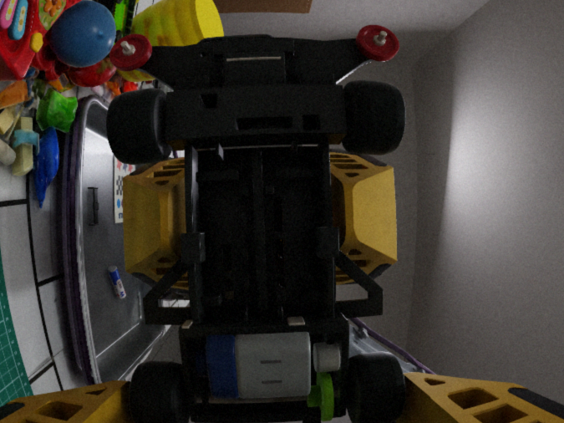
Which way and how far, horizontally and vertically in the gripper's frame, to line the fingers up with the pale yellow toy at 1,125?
195 millimetres to the left / 98 millimetres up
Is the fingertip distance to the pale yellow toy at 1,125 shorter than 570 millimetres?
yes
